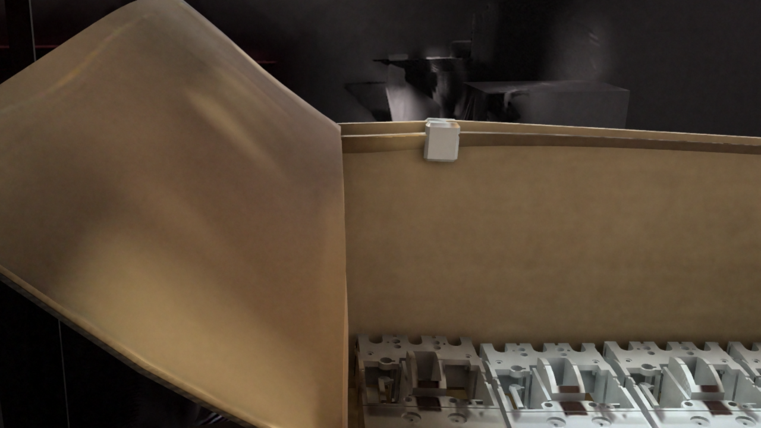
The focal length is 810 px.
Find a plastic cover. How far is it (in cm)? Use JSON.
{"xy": [418, 395], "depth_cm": 44.9}
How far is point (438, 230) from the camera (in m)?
0.495
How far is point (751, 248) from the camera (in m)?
0.507
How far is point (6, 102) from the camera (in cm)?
21.3
